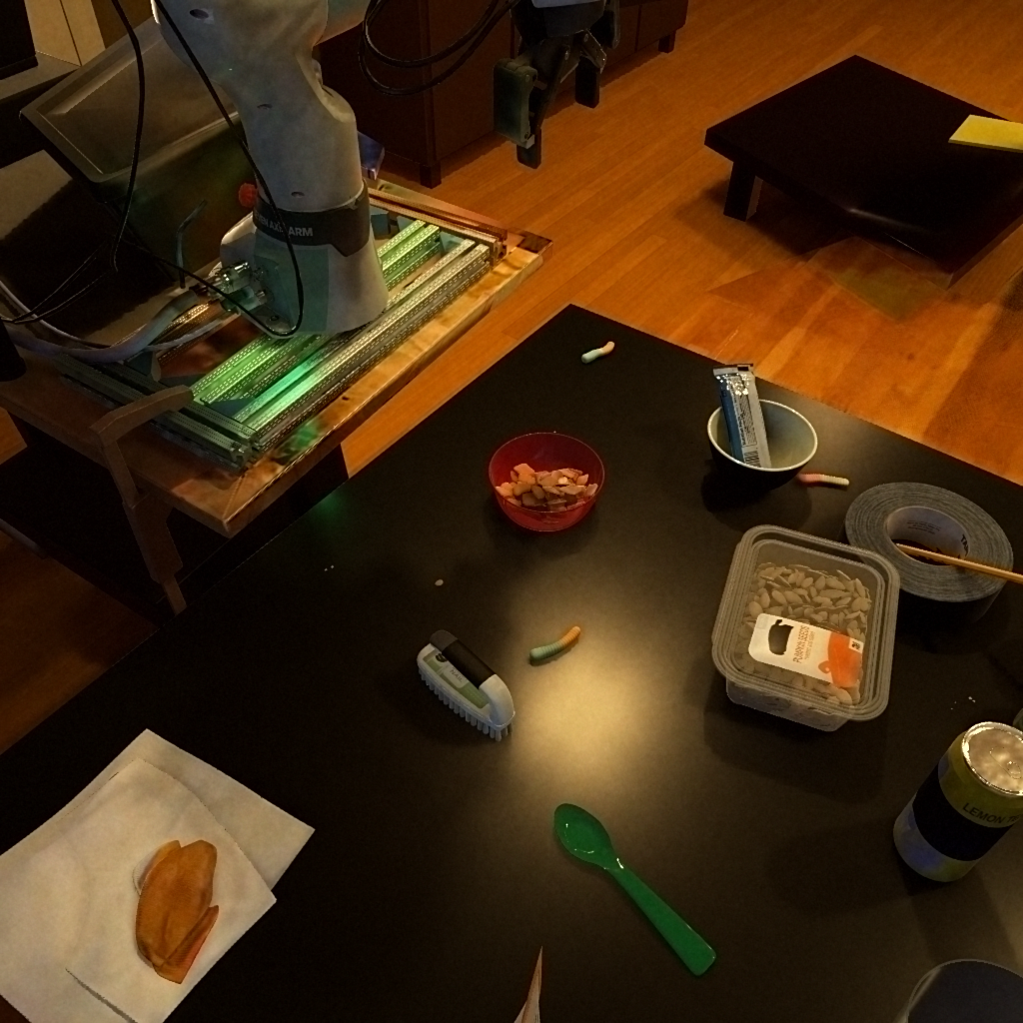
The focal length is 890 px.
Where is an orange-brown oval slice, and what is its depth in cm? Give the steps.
Pixel: (168, 871)
Edge pixels: (173, 840), (178, 983)
Size in the image = sqrt((178 - 173)^2 + (983 - 840)^2) = 143 px
Real size: about 10.5 cm
Depth = focal length * real size / size in the image = 890 * 10.5 / 143 = 65.3 cm
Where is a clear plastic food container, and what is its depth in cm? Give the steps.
Pixel: (845, 617)
Edge pixels: (719, 606), (892, 652)
Size in the image = sqrt((892 - 719)^2 + (652 - 606)^2) = 179 px
Real size: about 14.7 cm
Depth = focal length * real size / size in the image = 890 * 14.7 / 179 = 73.1 cm
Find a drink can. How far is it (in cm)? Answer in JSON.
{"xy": [961, 820], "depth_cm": 61.5}
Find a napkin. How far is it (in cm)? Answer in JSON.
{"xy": [77, 858], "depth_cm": 68.7}
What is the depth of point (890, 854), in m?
0.698
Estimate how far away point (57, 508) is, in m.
1.645
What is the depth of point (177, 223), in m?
1.106
